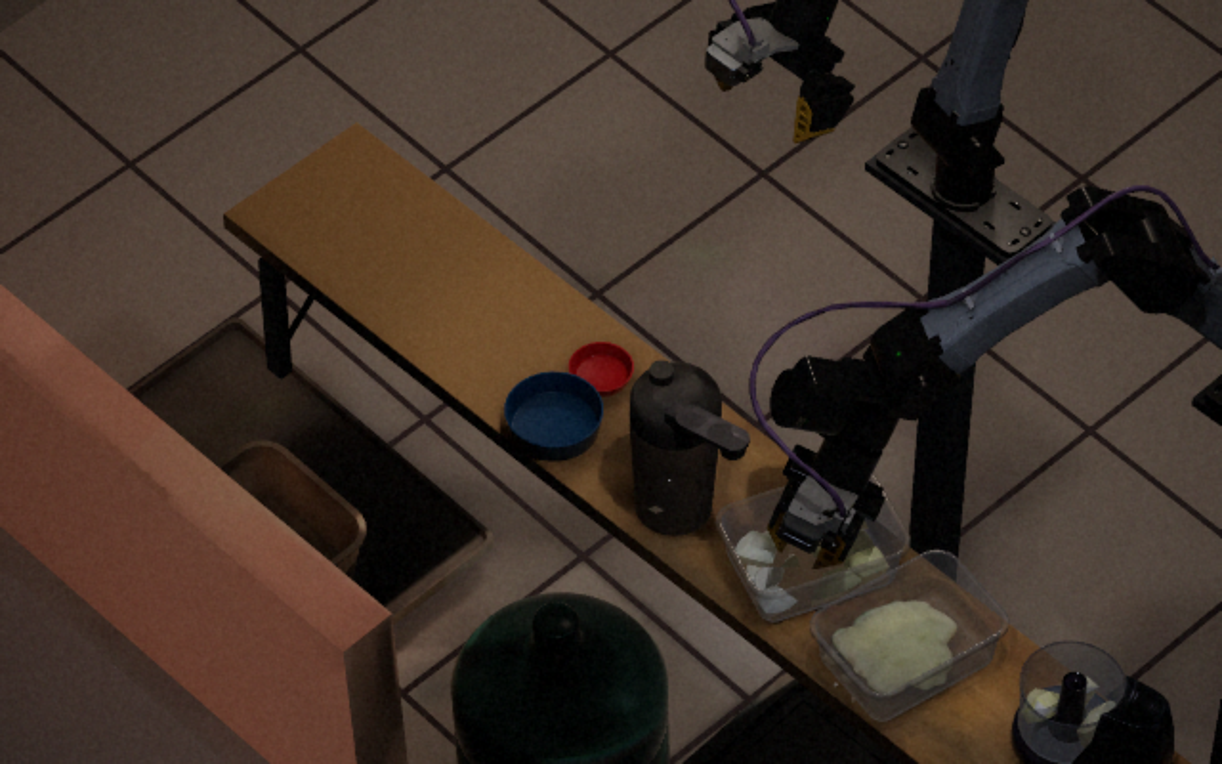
[INFO] true width of the blue dish: 0.10 m
[INFO] camera-to-blue dish distance: 4.68 m
[INFO] the dark grey container distance from viewpoint: 4.49 m
